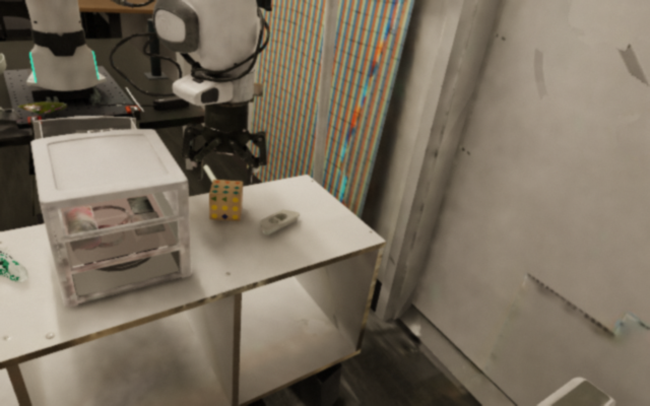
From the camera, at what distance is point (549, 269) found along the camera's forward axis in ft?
4.286

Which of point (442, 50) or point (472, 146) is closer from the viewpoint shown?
point (442, 50)

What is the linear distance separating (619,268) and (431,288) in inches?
28.53

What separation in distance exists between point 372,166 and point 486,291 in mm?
583

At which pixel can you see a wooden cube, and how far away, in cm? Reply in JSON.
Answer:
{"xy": [222, 190], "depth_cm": 84.1}

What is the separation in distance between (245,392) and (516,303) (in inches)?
37.20

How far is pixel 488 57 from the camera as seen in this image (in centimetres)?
134.3

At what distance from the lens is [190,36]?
689 mm

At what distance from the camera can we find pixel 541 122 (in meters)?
1.240

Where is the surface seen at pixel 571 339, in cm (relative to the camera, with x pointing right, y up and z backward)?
(71.2, -39.5, -129.2)

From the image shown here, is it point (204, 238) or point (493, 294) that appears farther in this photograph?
point (493, 294)

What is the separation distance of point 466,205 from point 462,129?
25.8 centimetres

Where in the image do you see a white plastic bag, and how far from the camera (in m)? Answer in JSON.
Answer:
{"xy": [20, 271], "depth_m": 0.644}

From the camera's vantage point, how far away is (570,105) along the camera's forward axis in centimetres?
116.5

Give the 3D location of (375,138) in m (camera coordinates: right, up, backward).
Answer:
(0.176, 0.226, -1.569)

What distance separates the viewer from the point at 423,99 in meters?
1.428

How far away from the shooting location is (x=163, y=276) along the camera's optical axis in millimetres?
692

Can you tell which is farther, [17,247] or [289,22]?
[289,22]

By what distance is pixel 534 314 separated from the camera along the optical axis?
1.381m
